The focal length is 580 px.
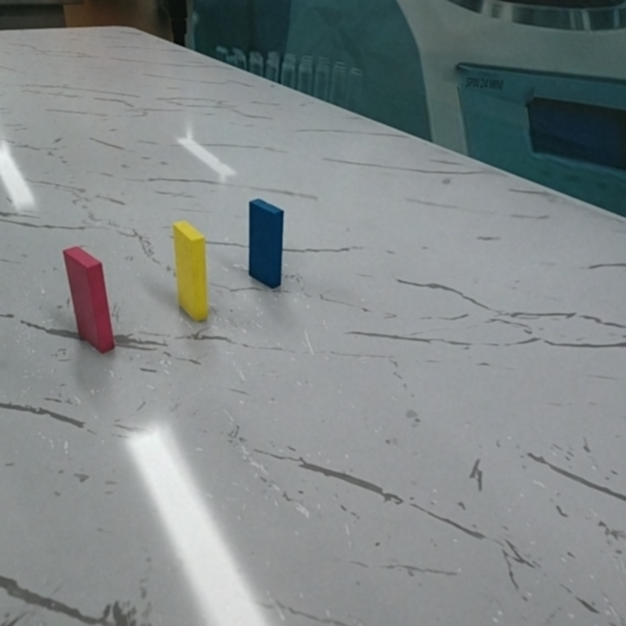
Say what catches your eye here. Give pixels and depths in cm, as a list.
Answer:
- blue domino (267, 250): 29.7 cm
- crimson domino (94, 303): 23.8 cm
- yellow domino (187, 233): 25.9 cm

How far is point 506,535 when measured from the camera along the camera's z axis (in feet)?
0.625

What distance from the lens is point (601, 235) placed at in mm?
396

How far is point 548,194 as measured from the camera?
0.453 metres

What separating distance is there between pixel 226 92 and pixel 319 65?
13.69 inches

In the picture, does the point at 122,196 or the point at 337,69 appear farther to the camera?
the point at 337,69

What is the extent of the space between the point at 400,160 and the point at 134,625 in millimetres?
419

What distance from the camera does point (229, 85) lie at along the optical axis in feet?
2.222

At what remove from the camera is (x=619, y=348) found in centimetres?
28.5

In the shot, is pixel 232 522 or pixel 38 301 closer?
pixel 232 522

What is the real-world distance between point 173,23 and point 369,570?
1319 millimetres

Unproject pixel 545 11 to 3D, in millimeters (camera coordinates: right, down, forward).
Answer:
(253, -329, 633)

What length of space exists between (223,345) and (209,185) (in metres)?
0.194

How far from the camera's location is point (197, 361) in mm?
254

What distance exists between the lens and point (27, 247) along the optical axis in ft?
1.077

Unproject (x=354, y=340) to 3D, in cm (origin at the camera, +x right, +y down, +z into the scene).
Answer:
(1.9, 1.3, 27.5)

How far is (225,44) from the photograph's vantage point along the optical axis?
1062 millimetres

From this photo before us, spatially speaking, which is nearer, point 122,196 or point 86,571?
point 86,571
